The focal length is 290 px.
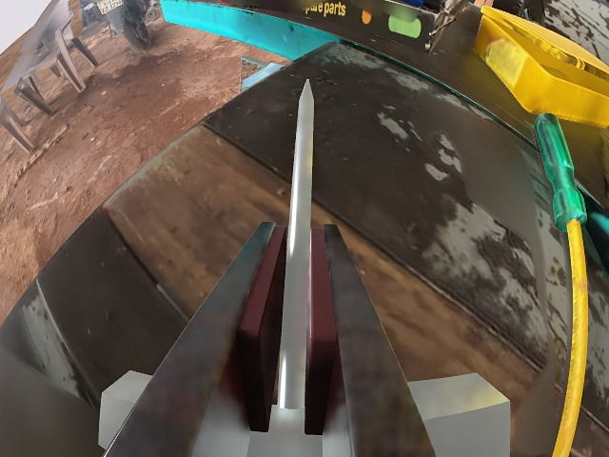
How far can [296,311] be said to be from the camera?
6.5 centimetres

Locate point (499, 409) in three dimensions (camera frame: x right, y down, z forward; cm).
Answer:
(4.2, 3.9, 4.3)

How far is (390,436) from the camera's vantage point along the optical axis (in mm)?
18

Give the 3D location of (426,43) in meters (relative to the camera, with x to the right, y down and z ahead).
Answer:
(0.108, -0.163, 0.201)

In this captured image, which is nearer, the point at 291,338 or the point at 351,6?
the point at 291,338

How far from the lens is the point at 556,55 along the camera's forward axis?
0.134 metres

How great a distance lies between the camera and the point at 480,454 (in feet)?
0.125

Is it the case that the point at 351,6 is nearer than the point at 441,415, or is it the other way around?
the point at 441,415

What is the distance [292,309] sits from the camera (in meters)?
0.066

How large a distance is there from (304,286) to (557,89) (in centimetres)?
25.9

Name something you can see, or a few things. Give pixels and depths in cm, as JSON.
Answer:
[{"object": "yellow plastic box", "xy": [535, 77], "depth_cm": 15.5}, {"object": "green screwdriver", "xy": [554, 159], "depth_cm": 13.5}]

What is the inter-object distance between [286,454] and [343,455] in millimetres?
34

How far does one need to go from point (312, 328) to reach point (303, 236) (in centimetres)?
4.4

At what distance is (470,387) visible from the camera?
52 mm

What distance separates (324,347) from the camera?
0.032 metres

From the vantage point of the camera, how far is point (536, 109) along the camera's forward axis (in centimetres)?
17.8

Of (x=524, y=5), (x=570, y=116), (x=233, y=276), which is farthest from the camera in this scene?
(x=524, y=5)
